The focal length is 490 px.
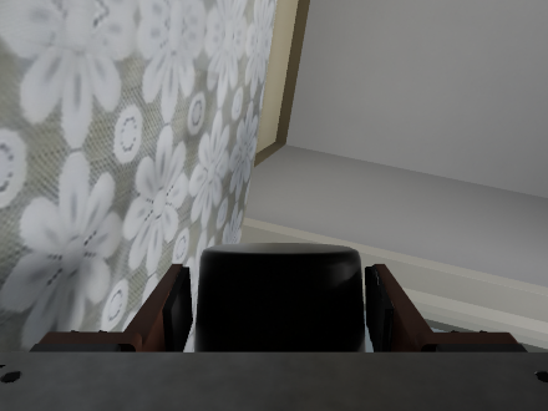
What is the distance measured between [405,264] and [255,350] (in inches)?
62.79

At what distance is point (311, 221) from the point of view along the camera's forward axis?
1986 millimetres

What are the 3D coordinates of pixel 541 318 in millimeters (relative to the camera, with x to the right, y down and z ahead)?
(907, 384, 1631)

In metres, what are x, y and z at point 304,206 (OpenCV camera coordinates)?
(0.137, 0.005, 2.165)

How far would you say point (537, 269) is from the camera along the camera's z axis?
1866mm

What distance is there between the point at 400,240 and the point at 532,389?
187.7 centimetres

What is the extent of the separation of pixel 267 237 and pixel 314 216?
1.131 feet

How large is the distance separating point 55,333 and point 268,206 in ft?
6.384

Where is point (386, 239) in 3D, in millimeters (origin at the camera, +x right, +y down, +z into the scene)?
(446, 137, 1915)

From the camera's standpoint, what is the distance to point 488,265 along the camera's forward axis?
182.0 cm

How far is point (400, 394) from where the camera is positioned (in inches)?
4.15

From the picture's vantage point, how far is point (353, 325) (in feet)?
0.602

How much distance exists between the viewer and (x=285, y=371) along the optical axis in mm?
113

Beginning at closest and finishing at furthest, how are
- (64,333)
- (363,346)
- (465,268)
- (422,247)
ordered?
(64,333)
(363,346)
(465,268)
(422,247)

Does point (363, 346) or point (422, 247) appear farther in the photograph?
point (422, 247)

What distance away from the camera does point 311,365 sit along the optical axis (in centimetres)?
11.6

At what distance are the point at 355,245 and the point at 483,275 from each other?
45.4 cm

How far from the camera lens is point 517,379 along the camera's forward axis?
0.361ft

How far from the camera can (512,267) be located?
1.848 m

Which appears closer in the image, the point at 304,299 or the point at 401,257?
the point at 304,299

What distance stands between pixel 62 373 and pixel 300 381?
56 mm

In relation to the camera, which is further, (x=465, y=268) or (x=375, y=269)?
(x=465, y=268)

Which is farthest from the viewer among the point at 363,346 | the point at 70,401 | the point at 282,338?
the point at 363,346
